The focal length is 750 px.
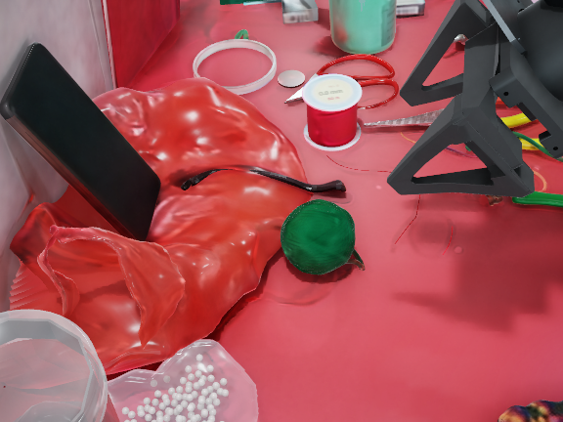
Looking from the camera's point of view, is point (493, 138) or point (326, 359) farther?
point (326, 359)

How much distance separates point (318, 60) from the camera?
2.505 feet

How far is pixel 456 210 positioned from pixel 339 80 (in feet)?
0.502

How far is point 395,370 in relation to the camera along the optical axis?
1.684 feet

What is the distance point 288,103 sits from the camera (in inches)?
28.26

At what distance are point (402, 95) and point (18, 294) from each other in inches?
11.79

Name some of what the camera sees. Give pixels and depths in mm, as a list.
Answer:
- white ring (246, 42): 778 mm
- red thread spool (338, 126): 652 mm
- small red scissors (387, 78): 728 mm
- green yarn ball (324, 234): 541 mm
- black phone (132, 193): 599 mm

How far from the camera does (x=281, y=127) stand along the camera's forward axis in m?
0.693

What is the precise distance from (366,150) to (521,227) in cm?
14.8

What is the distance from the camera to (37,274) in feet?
1.660

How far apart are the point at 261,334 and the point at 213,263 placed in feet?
0.208

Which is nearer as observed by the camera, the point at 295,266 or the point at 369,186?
the point at 295,266

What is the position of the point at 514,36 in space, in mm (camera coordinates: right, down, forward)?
(121, -91, 397)

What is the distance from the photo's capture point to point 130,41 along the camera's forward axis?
72.2 cm

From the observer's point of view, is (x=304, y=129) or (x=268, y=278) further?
(x=304, y=129)

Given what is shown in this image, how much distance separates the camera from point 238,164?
2.132 ft

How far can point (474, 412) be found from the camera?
1.608 feet

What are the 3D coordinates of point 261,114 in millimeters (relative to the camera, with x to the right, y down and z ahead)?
(-18, -88, 685)
